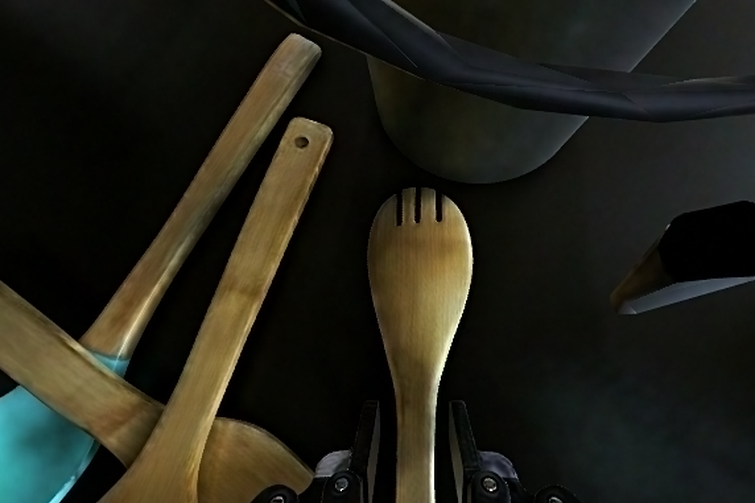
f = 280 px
Are my fingertips within 7 centimetres of the teal spoon at (x=135, y=296)? Yes or no?
no

Work out whether, in its camera frame, the gripper shifts up or down to point straight at the wooden fork spoon at (x=412, y=296). Reply in plain English.
The gripper, to aim squarely at the wooden fork spoon at (x=412, y=296), must move in the image up.

What distance is point (x=230, y=399) from the camera at (centimetres)? Reply in plain English.
The z-distance from the camera to point (x=230, y=399) is 15 centimetres.

does point (x=226, y=405) fall within 20 centimetres of gripper tips
Yes or no?
yes

If I want the fingers aimed exactly at point (x=177, y=136), how do I shift them without going forward (centimetres)? Reply in plain English.
The planar move that aligns the end effector with point (x=177, y=136) is 15 centimetres to the left and 14 centimetres up.

Please state the horizontal and vertical adjustment that aligns the gripper's axis with point (x=230, y=399). Answer in centimetres. Reply in plain English.
In the plane perpendicular to the gripper's axis, the tool must move to align with point (x=230, y=399) by 10 centimetres to the left and 0 centimetres up.

What forward advance puts the fingertips level with the wooden fork spoon at (x=412, y=296) (centimetres)? Reply in plain English.
Moving straight along its axis, the tool tip reaches the level of the wooden fork spoon at (x=412, y=296) after 2 centimetres.

